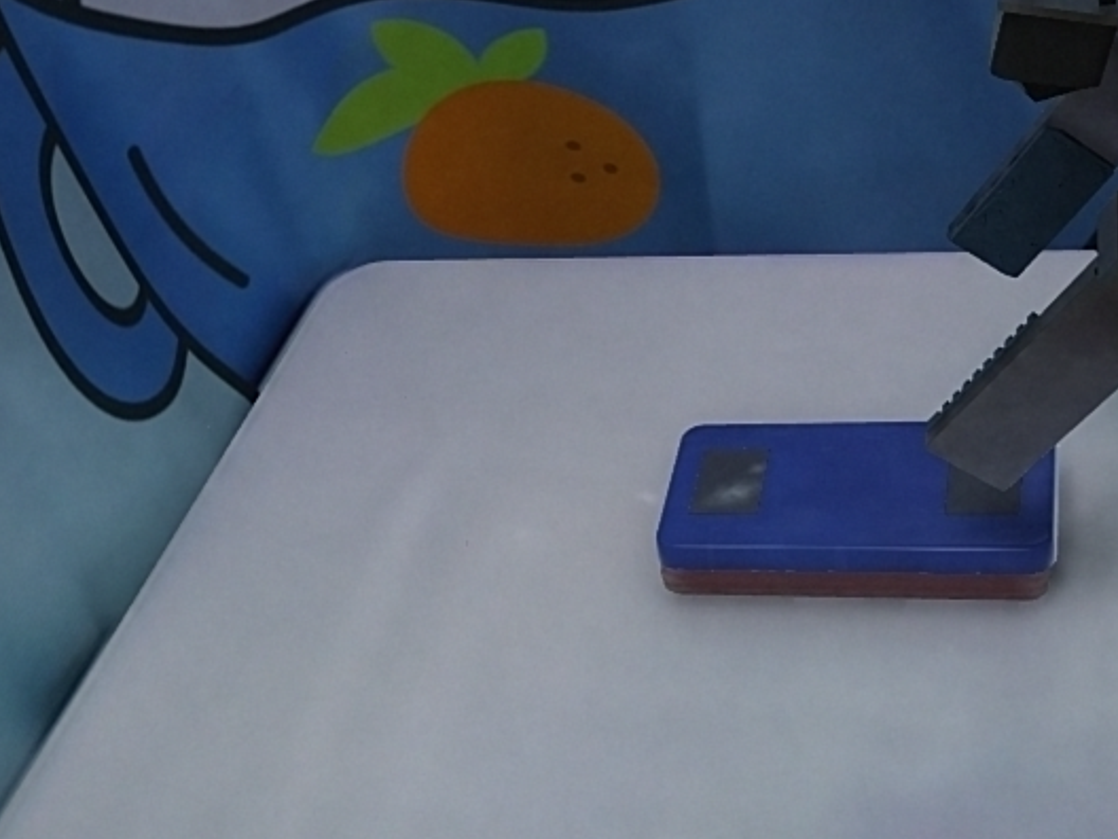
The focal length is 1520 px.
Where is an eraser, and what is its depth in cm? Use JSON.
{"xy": [742, 509], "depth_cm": 44.3}
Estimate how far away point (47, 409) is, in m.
0.456
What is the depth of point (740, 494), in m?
0.447
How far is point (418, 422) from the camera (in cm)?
54.2
